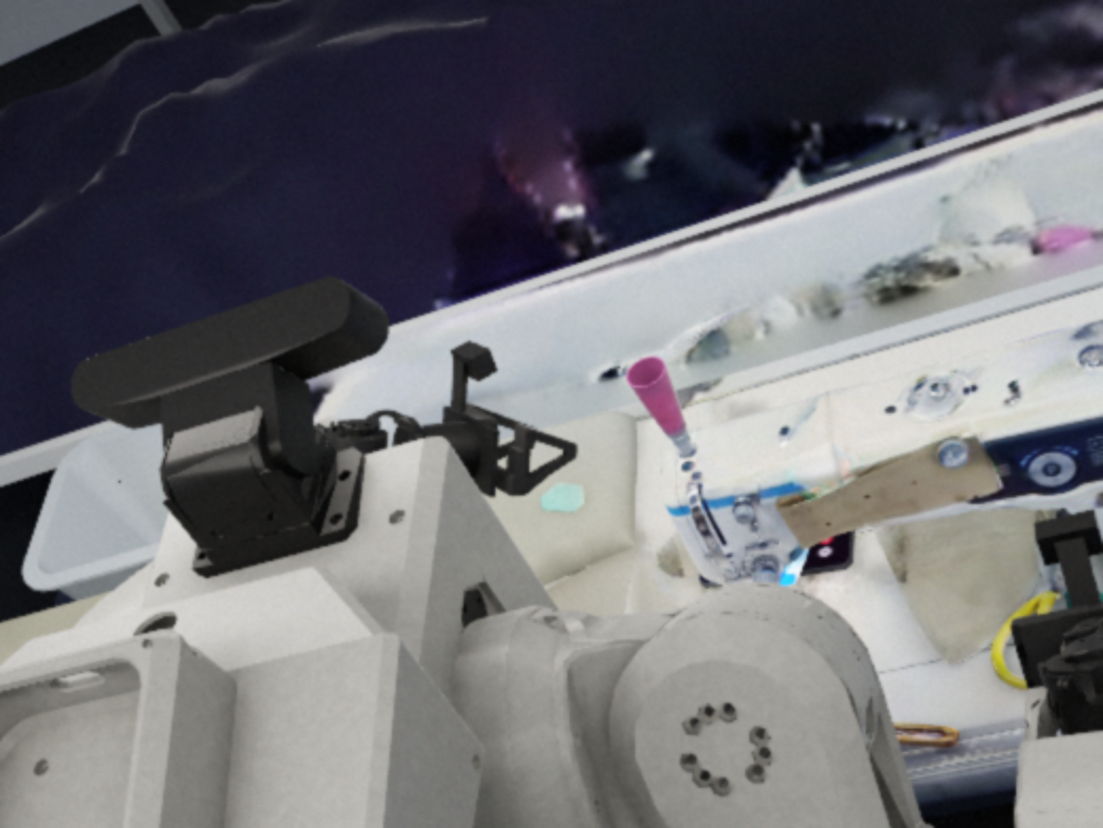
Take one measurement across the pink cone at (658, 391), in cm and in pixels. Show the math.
Real size ≈ 8.0 cm
Endpoints: (637, 360), (685, 429)
Size in pixels = √((685 − 637)² + (429 − 360)²) = 84 px
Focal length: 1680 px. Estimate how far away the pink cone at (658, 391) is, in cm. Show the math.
Depth = focal length × real size ÷ size in pixels = 1680 × 8.0 ÷ 84 = 160.0 cm
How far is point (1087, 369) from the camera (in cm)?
138.3
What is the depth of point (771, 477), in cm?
147.6
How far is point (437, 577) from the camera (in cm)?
84.7
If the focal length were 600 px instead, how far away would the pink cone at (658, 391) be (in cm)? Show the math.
Depth = focal length × real size ÷ size in pixels = 600 × 8.0 ÷ 84 = 57.1 cm
